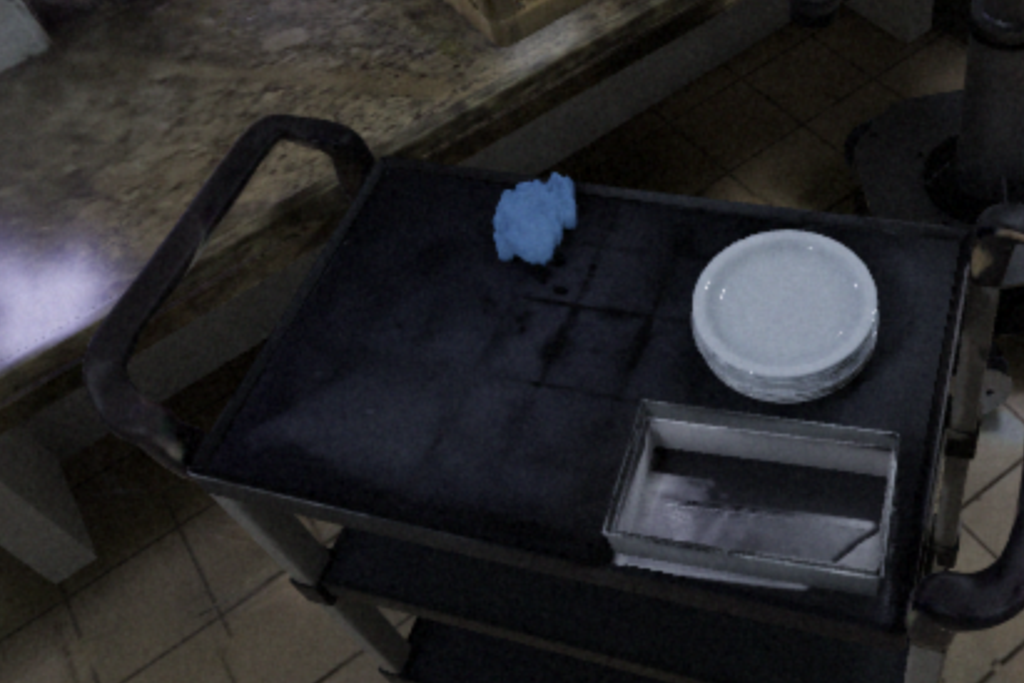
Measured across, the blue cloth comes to 0.11 m.
